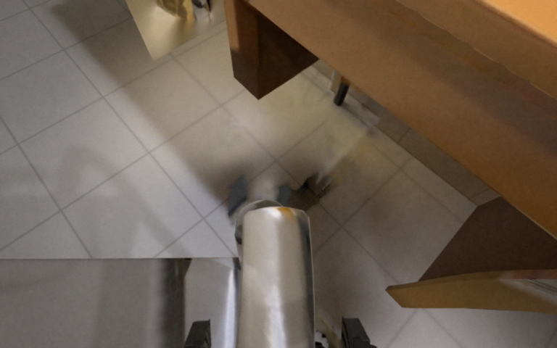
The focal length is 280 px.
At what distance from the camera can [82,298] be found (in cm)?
35.1

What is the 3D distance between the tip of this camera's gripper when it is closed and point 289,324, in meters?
0.012

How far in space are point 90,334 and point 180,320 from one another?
0.346ft

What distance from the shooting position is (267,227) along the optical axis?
187 mm

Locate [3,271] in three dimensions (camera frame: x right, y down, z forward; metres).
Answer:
(-0.348, 0.124, 0.359)

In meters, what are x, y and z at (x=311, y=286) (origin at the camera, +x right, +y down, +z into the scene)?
(0.021, 0.071, 0.180)

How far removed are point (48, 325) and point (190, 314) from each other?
166mm

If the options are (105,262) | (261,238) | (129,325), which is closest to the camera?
(261,238)

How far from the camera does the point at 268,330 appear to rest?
0.163m

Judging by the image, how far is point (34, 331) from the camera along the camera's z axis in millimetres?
335

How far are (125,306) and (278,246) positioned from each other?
0.911 feet

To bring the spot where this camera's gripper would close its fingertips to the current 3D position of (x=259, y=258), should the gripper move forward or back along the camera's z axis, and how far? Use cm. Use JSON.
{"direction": "forward", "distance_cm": 2.4}

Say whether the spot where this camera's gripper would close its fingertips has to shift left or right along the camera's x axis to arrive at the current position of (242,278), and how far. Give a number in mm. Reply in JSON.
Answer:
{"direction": "left", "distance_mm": 22}

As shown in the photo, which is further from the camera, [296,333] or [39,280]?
[39,280]

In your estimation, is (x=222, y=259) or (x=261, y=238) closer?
(x=261, y=238)

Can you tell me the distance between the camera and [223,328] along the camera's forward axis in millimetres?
343

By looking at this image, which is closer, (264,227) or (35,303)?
(264,227)

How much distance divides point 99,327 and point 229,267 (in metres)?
0.165

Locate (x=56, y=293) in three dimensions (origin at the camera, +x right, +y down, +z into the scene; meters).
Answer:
(-0.275, 0.149, 0.352)

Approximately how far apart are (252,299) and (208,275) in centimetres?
21.7

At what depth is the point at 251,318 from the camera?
6.59 inches

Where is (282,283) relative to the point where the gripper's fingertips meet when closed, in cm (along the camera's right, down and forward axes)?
(0.3, -1.8, 1.7)

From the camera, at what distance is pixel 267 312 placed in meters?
0.167

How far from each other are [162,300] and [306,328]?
0.255 meters

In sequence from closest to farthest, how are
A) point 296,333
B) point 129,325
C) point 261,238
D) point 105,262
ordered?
1. point 296,333
2. point 261,238
3. point 129,325
4. point 105,262

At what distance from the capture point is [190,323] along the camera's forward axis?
34.4 centimetres

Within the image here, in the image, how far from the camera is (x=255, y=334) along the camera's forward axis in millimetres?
164
